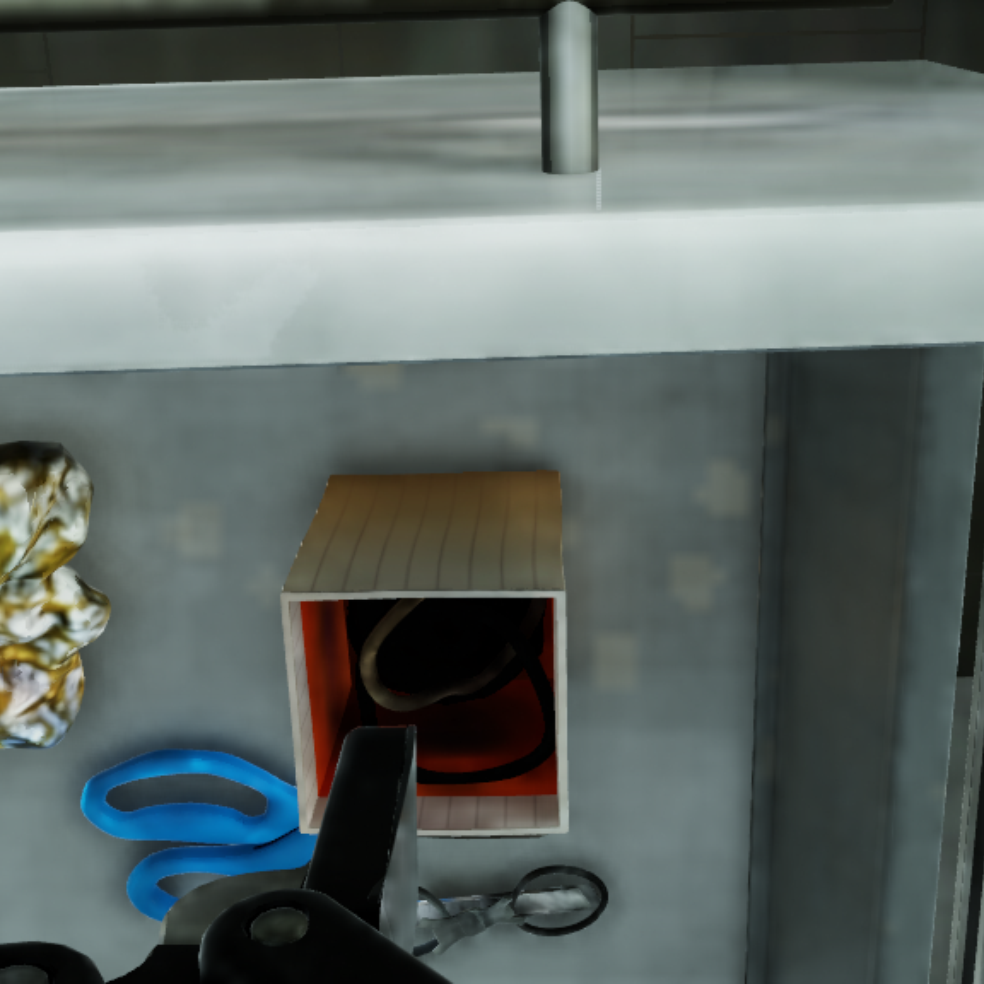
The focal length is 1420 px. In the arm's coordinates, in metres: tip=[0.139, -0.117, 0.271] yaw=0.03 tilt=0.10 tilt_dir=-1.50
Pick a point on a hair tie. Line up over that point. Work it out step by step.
Hair tie: pixel (549, 747)
Where the gripper would land: (623, 306)
Error right in the picture ≈ -0.021 m
Error up in the picture ≈ -0.099 m
Picture right, in the arm's axes = (cos(yaw), sin(yaw)) = (cos(0.03), sin(0.03)) = (1.000, 0.030)
Picture up, in the arm's axes = (-sin(yaw), cos(yaw)) = (-0.030, 1.000)
Move = error right × picture right + error up × picture up = -0.021 × (1.000, 0.030) + (-0.099) × (-0.030, 1.000) = (-0.018, -0.100) m
Goal = tip + move = (0.139, -0.117) + (-0.018, -0.100) = (0.121, -0.217) m
Length of the move = √((-0.018)² + (-0.100)²) = 0.102 m
Lined up before the move (within 0.02 m)? 0.102 ≥ 0.02, so no
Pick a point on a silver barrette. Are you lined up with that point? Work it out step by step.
Silver barrette: pixel (433, 909)
Where the gripper would land: (623, 306)
Error right in the picture ≈ -0.055 m
Error up in the picture ≈ -0.185 m
Picture right, in the arm's axes = (cos(yaw), sin(yaw)) = (cos(0.03), sin(0.03)) = (1.000, 0.030)
Picture up, in the arm's axes = (-sin(yaw), cos(yaw)) = (-0.030, 1.000)
Move = error right × picture right + error up × picture up = -0.055 × (1.000, 0.030) + (-0.185) × (-0.030, 1.000) = (-0.049, -0.187) m
Goal = tip + move = (0.139, -0.117) + (-0.049, -0.187) = (0.090, -0.304) m
Length of the move = √((-0.049)² + (-0.187)²) = 0.193 m
Lined up (within 0.02 m)? 0.193 ≥ 0.02, so no
